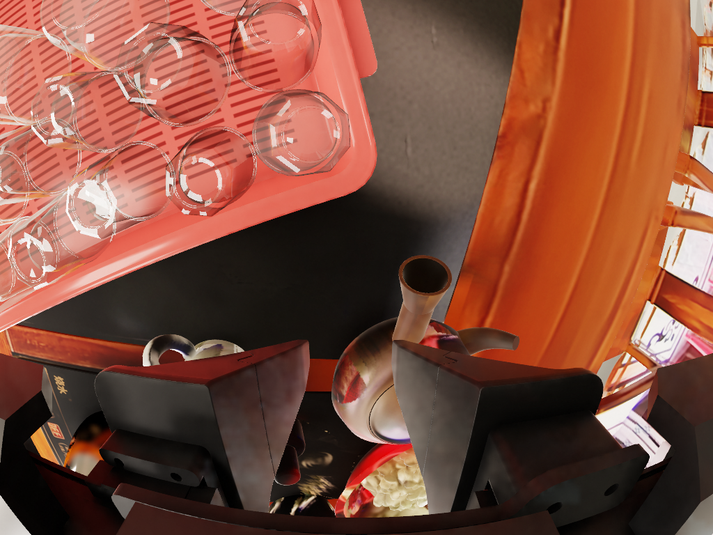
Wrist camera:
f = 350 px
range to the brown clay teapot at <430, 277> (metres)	0.19
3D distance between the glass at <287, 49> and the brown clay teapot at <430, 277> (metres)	0.14
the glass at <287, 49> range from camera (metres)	0.11
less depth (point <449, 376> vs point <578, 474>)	point <578, 474>
